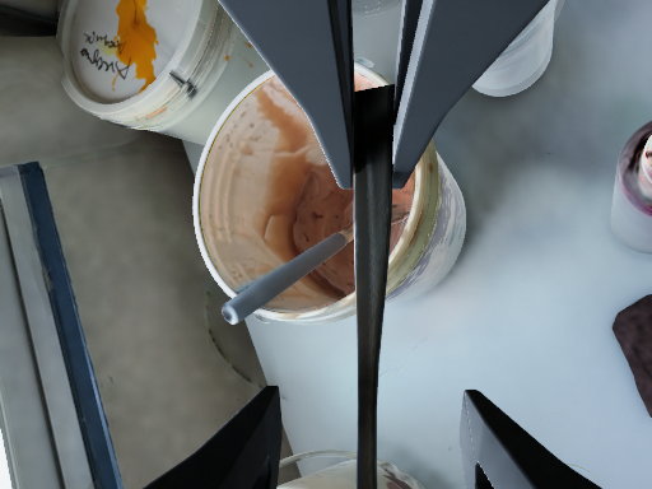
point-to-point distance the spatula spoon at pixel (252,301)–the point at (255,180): 15.2cm
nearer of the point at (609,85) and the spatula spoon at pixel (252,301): the spatula spoon at pixel (252,301)
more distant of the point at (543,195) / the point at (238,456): the point at (543,195)
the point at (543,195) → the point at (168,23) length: 37.6cm
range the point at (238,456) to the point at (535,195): 45.4cm
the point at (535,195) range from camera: 47.4cm
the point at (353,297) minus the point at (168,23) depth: -12.1cm
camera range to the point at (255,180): 47.4cm
